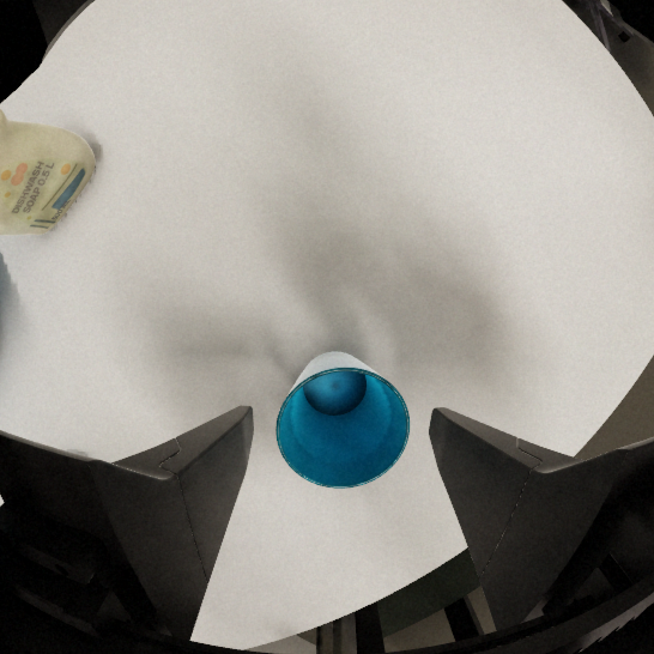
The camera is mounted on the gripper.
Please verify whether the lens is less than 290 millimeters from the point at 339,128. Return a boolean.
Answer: True
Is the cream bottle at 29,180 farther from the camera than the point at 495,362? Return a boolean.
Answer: False
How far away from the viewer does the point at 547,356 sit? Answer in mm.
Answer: About 154 millimeters.
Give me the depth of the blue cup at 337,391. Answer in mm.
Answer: About 148 millimeters.
